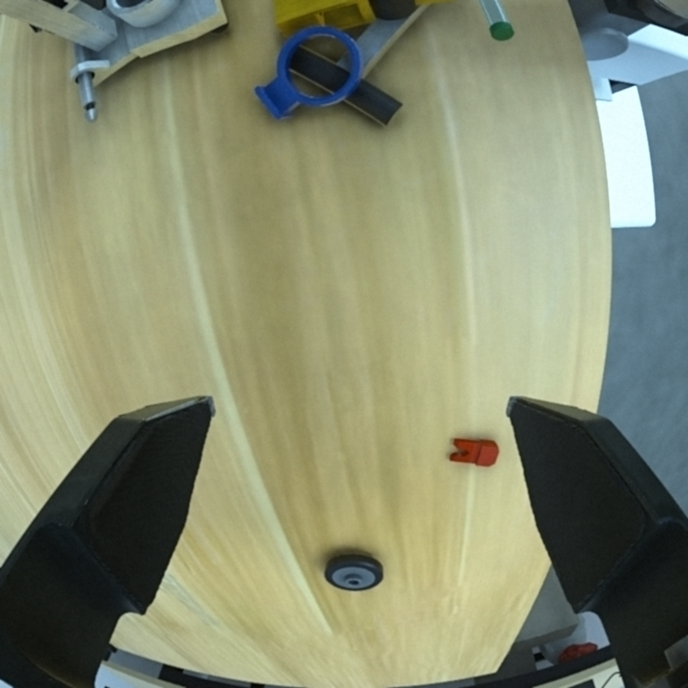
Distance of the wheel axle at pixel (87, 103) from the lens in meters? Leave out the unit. 0.120
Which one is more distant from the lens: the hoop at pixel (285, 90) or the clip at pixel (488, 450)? clip
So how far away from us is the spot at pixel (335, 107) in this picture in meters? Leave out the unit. 0.146
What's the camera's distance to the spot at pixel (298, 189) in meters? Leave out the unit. 0.162
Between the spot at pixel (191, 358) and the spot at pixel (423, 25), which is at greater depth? spot at pixel (191, 358)
